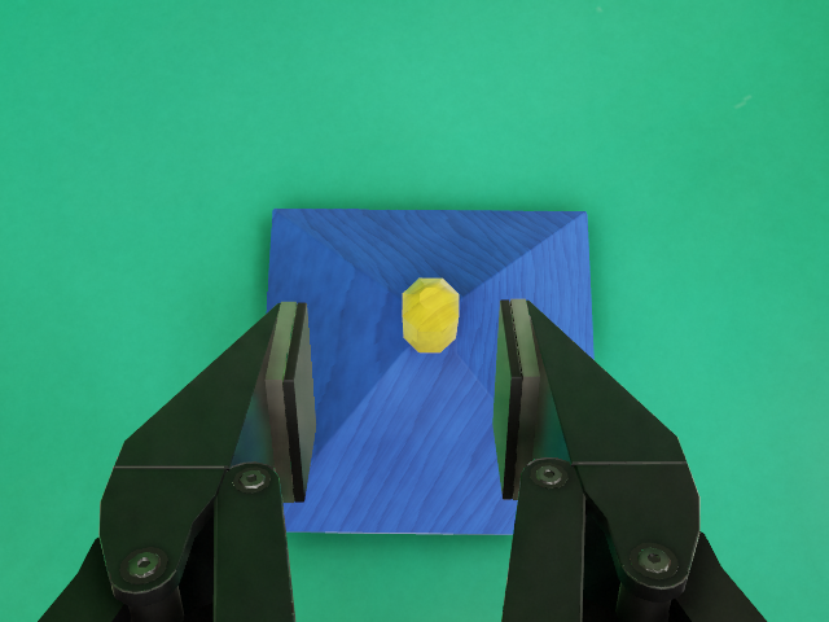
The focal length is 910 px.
> Is my hand nearer to the point at 639,175 or to the point at 622,18?
The point at 639,175.
> Camera view: the point at 92,34 left or right of the gripper?
Left.
> Distance from the jaw tips to the point at 92,34 along the approach axis in mm?
175 millimetres.
